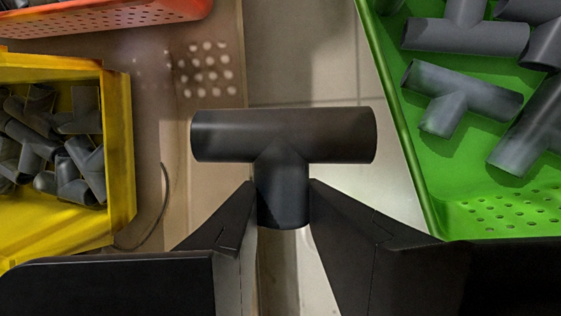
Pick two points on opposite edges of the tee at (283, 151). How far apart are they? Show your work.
Real size ≈ 4.3 cm
Edge pixels: (283, 107), (285, 230)
Size in the image = √((285 - 283)² + (230 - 107)²) = 123 px
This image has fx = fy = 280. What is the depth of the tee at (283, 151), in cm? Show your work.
Depth = focal length · real size / size in the image = 280 · 4.3 / 123 = 9.8 cm
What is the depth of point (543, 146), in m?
0.192
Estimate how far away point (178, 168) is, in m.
0.240
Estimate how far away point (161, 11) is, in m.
0.189
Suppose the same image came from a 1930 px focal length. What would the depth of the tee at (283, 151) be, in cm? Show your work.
Depth = focal length · real size / size in the image = 1930 · 4.3 / 123 = 67.5 cm
